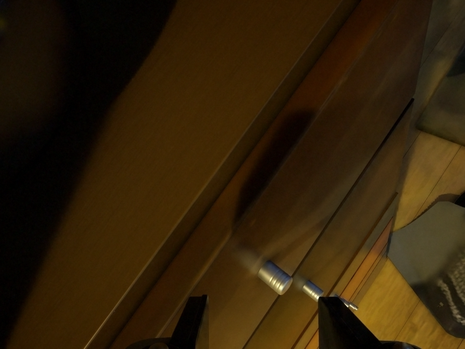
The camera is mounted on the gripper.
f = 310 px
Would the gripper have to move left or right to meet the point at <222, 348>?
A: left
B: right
A
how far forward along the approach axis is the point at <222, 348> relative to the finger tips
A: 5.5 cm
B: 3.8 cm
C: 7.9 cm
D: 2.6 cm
C
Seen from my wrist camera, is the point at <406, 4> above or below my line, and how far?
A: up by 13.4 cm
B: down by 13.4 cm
A
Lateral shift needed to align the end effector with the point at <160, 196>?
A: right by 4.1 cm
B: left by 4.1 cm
B
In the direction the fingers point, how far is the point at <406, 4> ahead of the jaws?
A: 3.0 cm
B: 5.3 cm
A
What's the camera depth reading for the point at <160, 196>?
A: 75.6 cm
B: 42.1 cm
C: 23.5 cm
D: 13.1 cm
D
